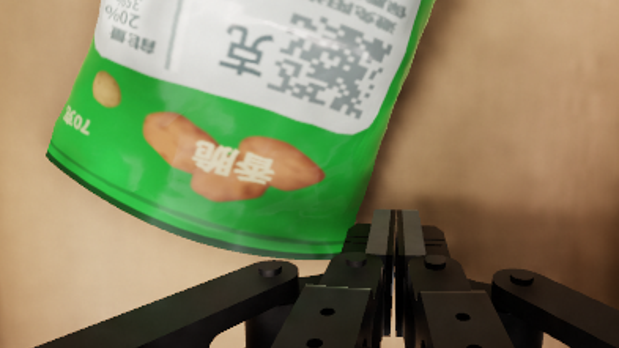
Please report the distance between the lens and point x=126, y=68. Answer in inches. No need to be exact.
6
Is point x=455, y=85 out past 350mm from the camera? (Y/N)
N
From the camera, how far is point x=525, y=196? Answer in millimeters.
169
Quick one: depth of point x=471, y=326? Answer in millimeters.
77
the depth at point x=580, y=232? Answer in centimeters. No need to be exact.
17
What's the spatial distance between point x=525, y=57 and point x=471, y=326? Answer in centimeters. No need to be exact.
11
